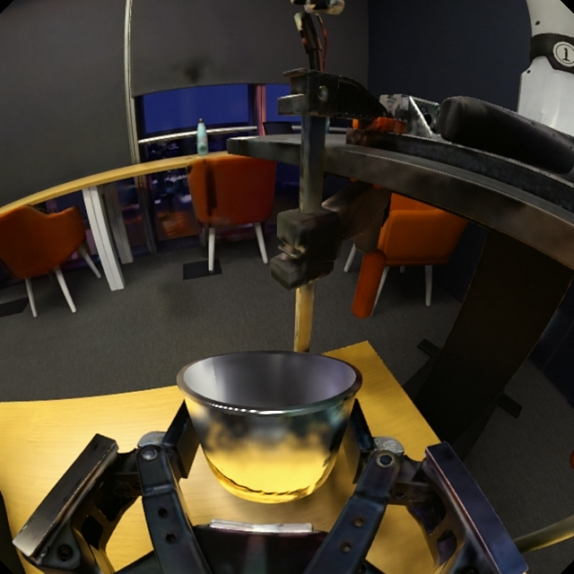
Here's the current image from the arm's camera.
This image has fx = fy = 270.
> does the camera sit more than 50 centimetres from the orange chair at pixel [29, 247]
Yes.
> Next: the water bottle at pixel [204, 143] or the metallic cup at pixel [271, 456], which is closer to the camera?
The metallic cup.
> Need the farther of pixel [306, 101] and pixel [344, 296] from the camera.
Pixel [344, 296].
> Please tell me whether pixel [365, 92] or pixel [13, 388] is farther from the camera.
Pixel [13, 388].
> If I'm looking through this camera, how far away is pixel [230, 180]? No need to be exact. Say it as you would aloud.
One hundred forty-one centimetres.
